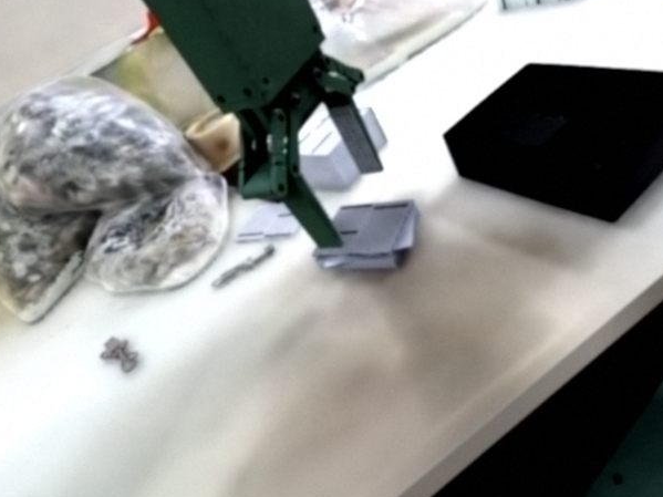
- camera-to-spot at (619, 230) distance: 308 millimeters.
- the spot at (79, 426) depth (from camera): 443 millimeters.
- measured depth of the spot at (140, 208): 653 millimeters.
- the spot at (557, 421) or the spot at (617, 4) in front: The spot at (617, 4).
- camera-to-spot at (653, 287) distance: 269 millimeters.
